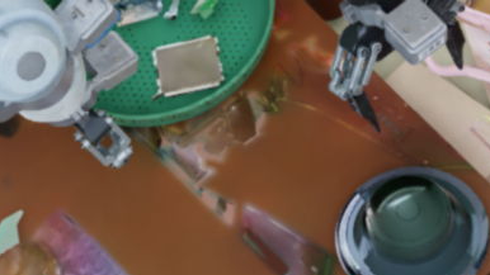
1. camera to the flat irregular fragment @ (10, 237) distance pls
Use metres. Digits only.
1.66
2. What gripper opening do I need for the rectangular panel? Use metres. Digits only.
0.07
